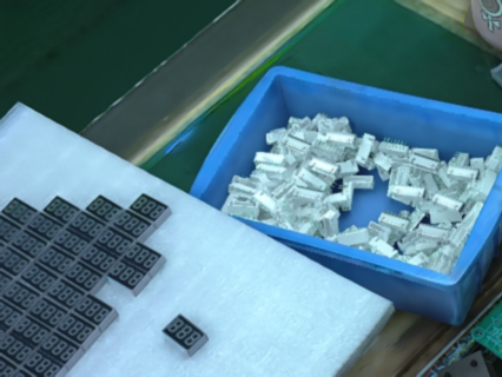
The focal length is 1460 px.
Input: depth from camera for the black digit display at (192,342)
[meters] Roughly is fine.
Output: 0.84
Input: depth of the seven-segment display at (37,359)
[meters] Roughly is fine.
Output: 0.85
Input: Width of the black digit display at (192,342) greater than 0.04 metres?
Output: no
